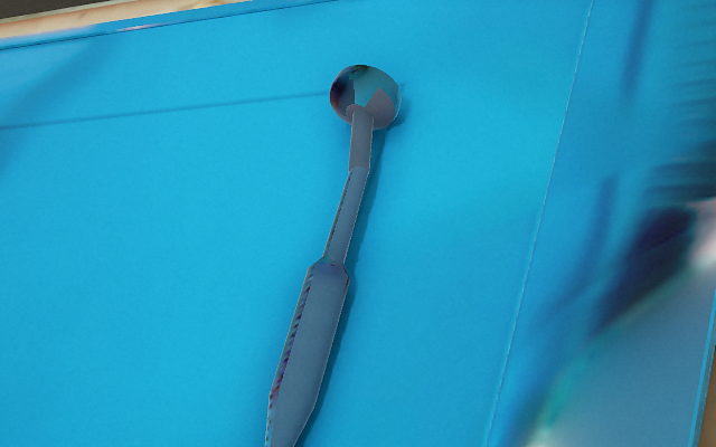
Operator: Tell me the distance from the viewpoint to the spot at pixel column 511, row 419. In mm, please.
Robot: 307
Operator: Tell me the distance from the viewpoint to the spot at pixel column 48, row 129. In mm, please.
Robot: 443
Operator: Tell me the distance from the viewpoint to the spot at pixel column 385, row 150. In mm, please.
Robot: 376
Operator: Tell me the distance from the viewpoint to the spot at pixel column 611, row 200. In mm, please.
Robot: 333
